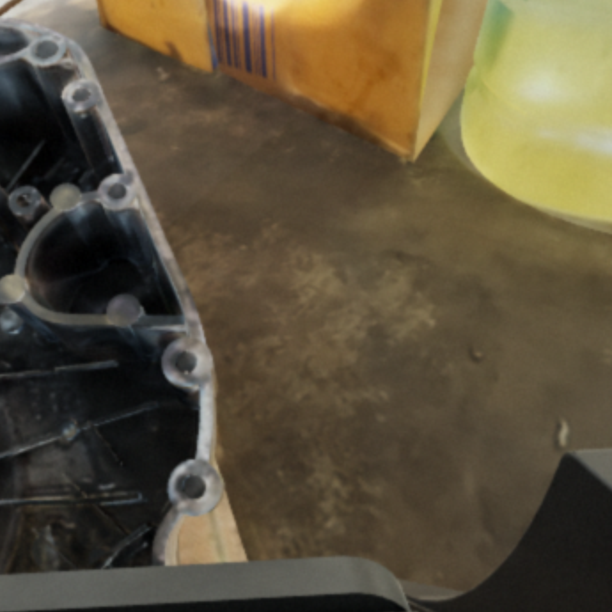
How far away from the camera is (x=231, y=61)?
2.264 feet

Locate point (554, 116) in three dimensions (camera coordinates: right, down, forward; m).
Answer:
(0.190, -0.151, 0.454)

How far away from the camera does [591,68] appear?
0.418 metres

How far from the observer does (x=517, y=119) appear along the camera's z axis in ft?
1.609

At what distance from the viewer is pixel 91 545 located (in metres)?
0.242

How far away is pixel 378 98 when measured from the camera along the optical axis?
0.557 metres

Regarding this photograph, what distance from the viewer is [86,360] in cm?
27.4

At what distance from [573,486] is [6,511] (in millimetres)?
281

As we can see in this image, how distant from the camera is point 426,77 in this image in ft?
1.669

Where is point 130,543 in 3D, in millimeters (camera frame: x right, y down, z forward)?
(-90, 119, 245)

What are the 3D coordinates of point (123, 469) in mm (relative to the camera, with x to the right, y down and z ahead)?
(-98, 86, 258)

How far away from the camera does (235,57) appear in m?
0.679

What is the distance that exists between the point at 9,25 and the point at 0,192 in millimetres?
94

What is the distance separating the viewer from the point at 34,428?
0.258 m
